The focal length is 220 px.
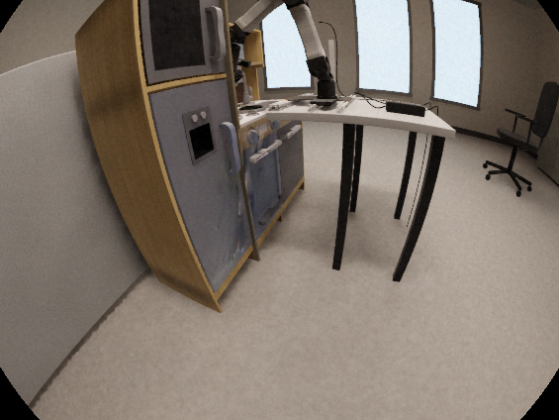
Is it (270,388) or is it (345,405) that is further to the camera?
(270,388)

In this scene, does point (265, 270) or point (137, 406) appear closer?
point (137, 406)

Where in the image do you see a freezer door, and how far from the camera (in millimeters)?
(176,30), 365 millimeters

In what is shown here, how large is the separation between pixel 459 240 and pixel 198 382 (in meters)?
1.371

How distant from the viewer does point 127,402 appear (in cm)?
43.3

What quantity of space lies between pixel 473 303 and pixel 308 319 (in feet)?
2.357

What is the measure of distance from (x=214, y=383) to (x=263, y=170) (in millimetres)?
832

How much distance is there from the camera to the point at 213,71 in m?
0.526

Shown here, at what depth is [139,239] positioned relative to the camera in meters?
0.734

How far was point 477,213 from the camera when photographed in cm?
110.8

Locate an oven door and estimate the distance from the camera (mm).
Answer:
[256,169], 878 mm

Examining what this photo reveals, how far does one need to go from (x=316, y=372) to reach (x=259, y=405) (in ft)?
0.668

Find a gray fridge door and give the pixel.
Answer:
(202,194)

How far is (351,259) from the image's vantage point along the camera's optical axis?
0.969 metres

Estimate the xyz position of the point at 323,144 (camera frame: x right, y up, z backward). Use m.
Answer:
(0.474, 0.712, -2.332)

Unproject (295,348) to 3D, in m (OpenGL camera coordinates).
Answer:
(0.052, -0.463, -0.654)

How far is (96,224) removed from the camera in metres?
0.663

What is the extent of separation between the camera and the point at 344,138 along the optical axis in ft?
2.015

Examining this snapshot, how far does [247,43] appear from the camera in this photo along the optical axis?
108.2 cm

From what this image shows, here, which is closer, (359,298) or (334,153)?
(359,298)

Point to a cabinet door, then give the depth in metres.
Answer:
(294, 153), 1.220 metres
